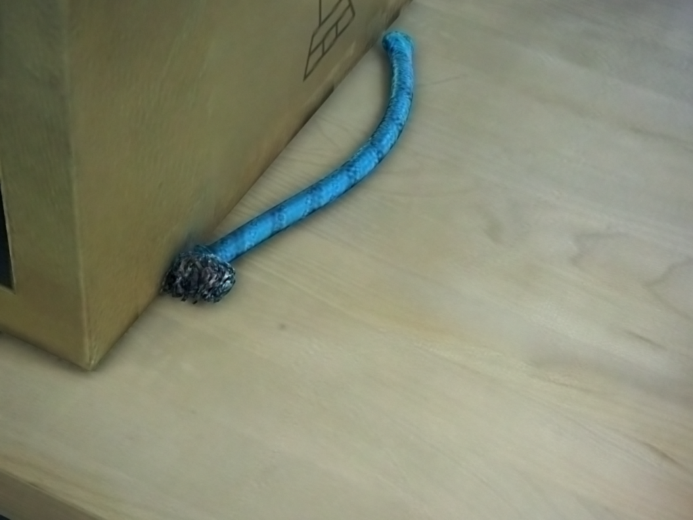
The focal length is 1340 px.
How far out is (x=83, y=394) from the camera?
1.926 feet

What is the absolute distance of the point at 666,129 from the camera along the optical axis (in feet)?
2.47

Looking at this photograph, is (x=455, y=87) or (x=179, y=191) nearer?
(x=179, y=191)

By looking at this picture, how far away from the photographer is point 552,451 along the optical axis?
58.6 centimetres

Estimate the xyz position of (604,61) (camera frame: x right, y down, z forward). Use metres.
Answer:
(0.153, -0.118, 0.794)

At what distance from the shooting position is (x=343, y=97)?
0.75 m

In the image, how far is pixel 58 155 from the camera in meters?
0.51

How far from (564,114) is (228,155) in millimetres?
214

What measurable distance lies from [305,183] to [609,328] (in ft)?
0.57

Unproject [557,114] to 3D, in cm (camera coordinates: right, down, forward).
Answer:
(11.9, -8.2, 75.5)

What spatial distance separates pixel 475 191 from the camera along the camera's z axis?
2.306 feet

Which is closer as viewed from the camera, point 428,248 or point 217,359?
point 217,359

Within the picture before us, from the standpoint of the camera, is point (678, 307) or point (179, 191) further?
point (678, 307)

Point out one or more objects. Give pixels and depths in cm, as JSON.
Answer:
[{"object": "blue cord", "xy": [189, 268], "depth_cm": 62.6}]

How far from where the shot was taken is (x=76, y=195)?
52.0 cm

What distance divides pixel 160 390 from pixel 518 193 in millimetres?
226

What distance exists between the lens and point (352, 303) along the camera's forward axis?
2.096 feet

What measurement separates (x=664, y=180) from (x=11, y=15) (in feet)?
1.27
